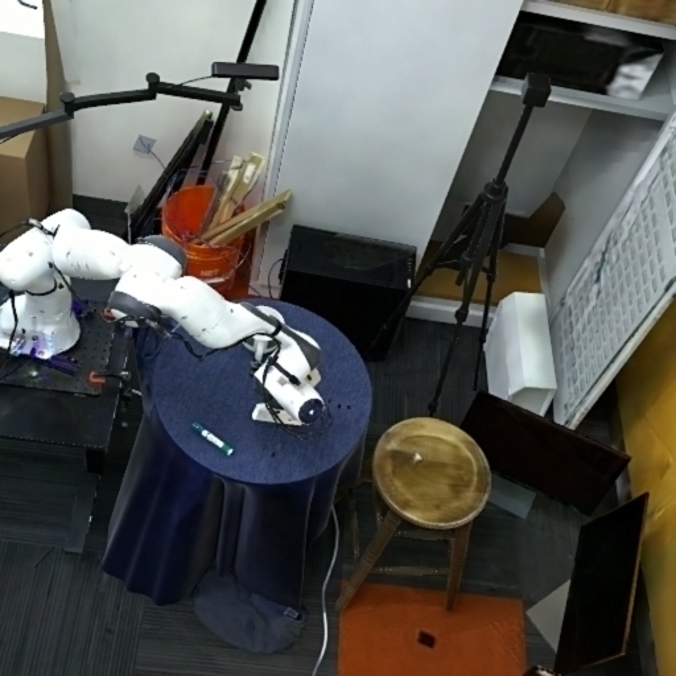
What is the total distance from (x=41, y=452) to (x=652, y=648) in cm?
208.9

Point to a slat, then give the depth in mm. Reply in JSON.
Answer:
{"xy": [276, 198], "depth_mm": 3316}

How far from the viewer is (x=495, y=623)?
319.4cm

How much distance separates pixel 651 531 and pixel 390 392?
1033 mm

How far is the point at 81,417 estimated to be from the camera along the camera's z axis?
8.168ft

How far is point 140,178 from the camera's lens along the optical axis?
3741 millimetres

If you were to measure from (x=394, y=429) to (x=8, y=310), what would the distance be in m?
1.115

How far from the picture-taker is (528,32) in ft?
9.440

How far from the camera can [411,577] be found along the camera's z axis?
323.7 cm

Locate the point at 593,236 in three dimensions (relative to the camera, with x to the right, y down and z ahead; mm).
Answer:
(942, -372, 3618)

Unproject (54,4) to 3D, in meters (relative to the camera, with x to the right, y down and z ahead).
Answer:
(-0.896, -1.055, 3.106)

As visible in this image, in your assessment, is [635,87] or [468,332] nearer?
[635,87]

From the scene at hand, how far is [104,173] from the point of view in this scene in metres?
3.727

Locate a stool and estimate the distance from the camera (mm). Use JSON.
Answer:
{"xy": [424, 491], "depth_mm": 2756}

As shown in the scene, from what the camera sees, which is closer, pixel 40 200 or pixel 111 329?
pixel 111 329

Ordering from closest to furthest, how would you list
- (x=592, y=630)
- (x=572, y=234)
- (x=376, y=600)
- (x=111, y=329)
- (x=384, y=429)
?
(x=111, y=329) → (x=592, y=630) → (x=376, y=600) → (x=384, y=429) → (x=572, y=234)

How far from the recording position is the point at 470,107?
302.3cm

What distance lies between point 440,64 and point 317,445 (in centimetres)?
118.7

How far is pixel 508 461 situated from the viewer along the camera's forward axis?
10.691 feet
